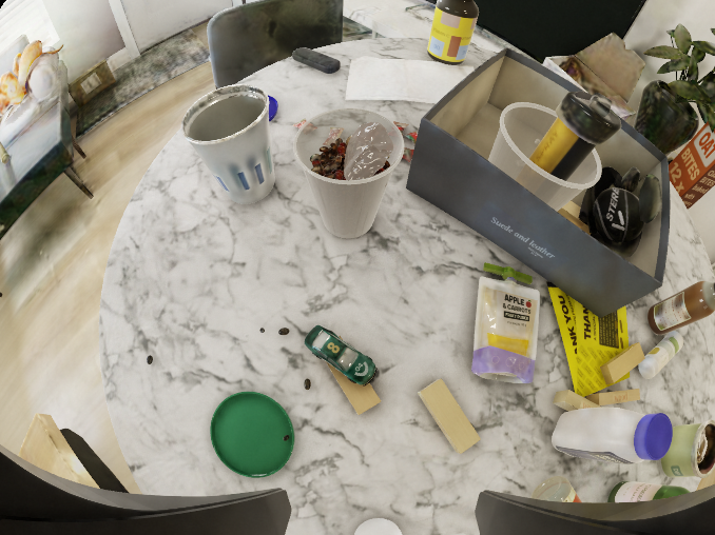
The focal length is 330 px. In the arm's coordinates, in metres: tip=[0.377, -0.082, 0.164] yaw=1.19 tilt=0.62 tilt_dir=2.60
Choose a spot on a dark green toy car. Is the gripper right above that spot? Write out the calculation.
Dark green toy car: at (326, 343)
Where the gripper would land: (362, 440)
Offset right in the picture ~ -0.035 m
Offset up in the picture ~ 0.088 m
Picture right, in the arm's axes = (cos(yaw), sin(yaw)) = (cos(1.19), sin(1.19)) = (0.372, 0.928)
Picture up, in the arm's axes = (-sin(yaw), cos(yaw)) = (-0.928, 0.372)
Move = offset right * picture right + offset up * picture up = -0.035 * (0.372, 0.928) + 0.088 * (-0.928, 0.372) = (-0.095, 0.000) m
New position = tip + move = (0.377, -0.082) + (-0.095, 0.000) = (0.282, -0.082) m
Distance to move = sqrt((-0.095)**2 + 0.000**2) = 0.095 m
Lined up (within 0.02 m)? 0.095 >= 0.02, so no
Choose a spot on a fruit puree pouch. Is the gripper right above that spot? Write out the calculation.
Fruit puree pouch: at (515, 312)
Where the gripper would land: (362, 440)
Offset right in the picture ~ 0.156 m
Offset up in the picture ~ 0.127 m
Picture right, in the arm's axes = (cos(yaw), sin(yaw)) = (cos(1.19), sin(1.19)) = (0.372, 0.928)
Picture up, in the arm's axes = (-sin(yaw), cos(yaw)) = (-0.928, 0.372)
Move = offset right * picture right + offset up * picture up = 0.156 * (0.372, 0.928) + 0.127 * (-0.928, 0.372) = (-0.060, 0.192) m
New position = tip + move = (0.377, -0.082) + (-0.060, 0.192) = (0.317, 0.110) m
Distance to move = sqrt((-0.060)**2 + 0.192**2) = 0.201 m
Lined up (within 0.02 m)? 0.201 >= 0.02, so no
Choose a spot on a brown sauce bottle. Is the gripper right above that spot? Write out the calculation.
Brown sauce bottle: at (685, 303)
Where the gripper would land: (362, 440)
Offset right in the picture ~ 0.403 m
Offset up in the picture ~ 0.119 m
Picture right, in the arm's axes = (cos(yaw), sin(yaw)) = (cos(1.19), sin(1.19)) = (0.372, 0.928)
Picture up, in the arm's axes = (-sin(yaw), cos(yaw)) = (-0.928, 0.372)
Move = offset right * picture right + offset up * picture up = 0.403 * (0.372, 0.928) + 0.119 * (-0.928, 0.372) = (0.039, 0.418) m
New position = tip + move = (0.377, -0.082) + (0.039, 0.418) = (0.416, 0.336) m
Distance to move = sqrt(0.039**2 + 0.418**2) = 0.420 m
Lined up (within 0.02 m)? 0.420 >= 0.02, so no
